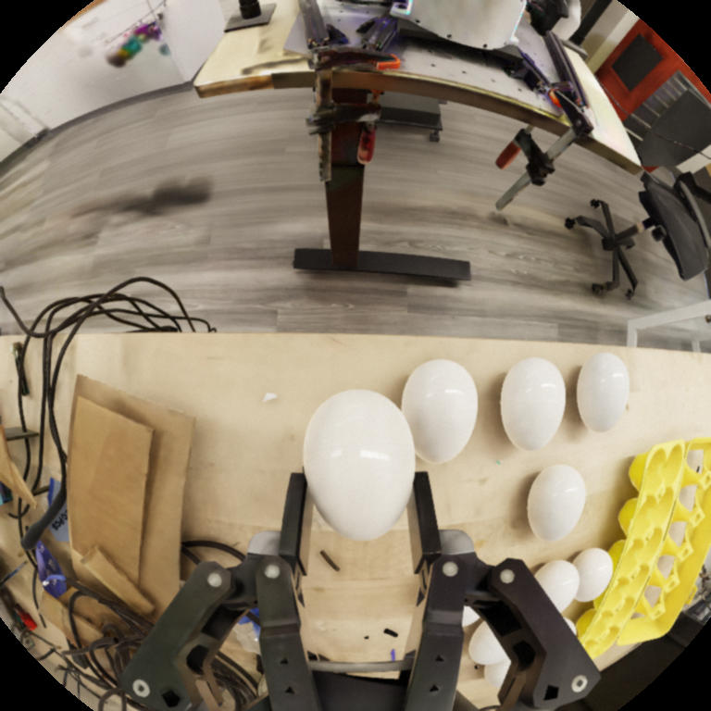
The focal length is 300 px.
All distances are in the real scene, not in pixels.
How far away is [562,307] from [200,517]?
152.4cm

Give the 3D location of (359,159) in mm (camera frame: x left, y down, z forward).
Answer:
(-7, -313, 418)

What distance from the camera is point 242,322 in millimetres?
1121

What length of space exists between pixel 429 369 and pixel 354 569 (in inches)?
6.17

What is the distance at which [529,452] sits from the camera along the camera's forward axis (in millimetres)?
197

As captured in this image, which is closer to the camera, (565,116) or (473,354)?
(473,354)

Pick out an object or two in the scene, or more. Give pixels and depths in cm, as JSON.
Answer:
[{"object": "small cardboard strip", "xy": [100, 566], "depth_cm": 13.5}, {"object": "yellow egg carton", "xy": [662, 474], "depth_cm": 19.0}, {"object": "white egg", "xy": [360, 426], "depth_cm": 10.4}, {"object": "cardboard sheet", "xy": [103, 497], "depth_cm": 14.5}]

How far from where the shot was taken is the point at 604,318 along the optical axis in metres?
1.204

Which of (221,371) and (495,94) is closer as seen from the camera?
(221,371)

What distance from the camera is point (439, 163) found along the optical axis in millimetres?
1216

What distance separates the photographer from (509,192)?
417 mm

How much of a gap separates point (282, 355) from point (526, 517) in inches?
8.90

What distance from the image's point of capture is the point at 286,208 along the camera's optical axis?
116.4cm

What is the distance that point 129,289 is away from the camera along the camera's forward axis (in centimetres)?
110.7

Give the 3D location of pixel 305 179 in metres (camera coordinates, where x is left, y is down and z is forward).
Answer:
(0.219, -0.780, 1.178)

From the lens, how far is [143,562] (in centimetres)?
15.1

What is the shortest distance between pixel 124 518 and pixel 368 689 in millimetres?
196

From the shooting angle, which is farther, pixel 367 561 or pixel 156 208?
pixel 156 208
